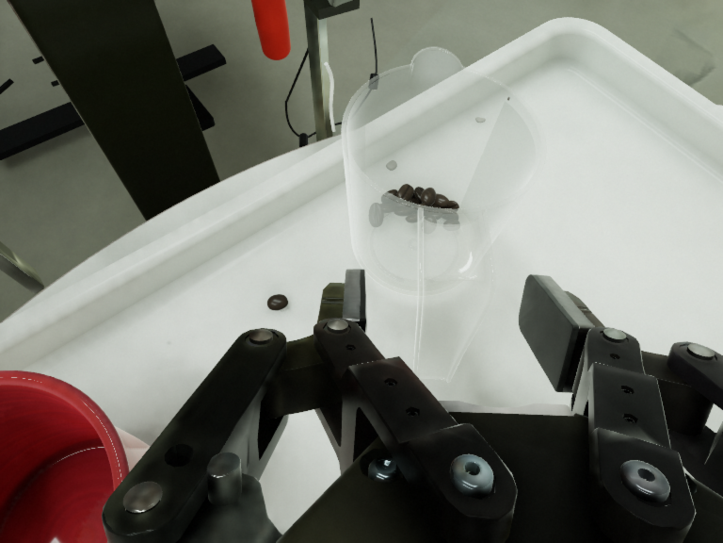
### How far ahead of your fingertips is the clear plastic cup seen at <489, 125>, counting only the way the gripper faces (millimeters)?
80 mm.

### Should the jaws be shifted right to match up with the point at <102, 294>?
No.

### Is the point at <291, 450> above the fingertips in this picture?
No.

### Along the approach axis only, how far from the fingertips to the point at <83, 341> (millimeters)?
48 mm.

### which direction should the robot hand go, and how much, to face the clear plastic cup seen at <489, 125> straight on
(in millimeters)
31 mm to the right, 47 mm up.

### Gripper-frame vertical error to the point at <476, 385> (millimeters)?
68 mm down.

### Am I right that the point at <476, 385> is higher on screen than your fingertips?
No.

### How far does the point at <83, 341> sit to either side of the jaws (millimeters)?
163 mm to the left.

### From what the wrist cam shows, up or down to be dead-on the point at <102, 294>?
Down.

